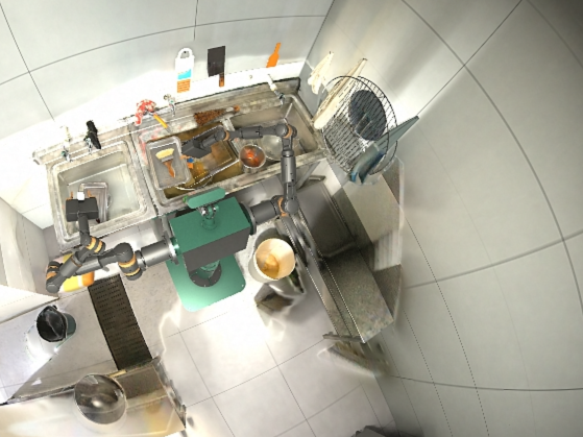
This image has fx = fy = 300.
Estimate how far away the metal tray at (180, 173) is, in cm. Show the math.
Real size: about 20.5 cm
Edge pixels: (149, 167), (185, 158)
Size in the image = sqrt((185 - 149)^2 + (167 - 158)^2) = 37 px
Distance from the camera = focal length * real size / size in the image = 300 * 20.5 / 37 = 166.2 cm
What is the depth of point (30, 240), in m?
1.86
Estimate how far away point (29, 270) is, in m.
1.67
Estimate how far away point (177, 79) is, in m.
1.50
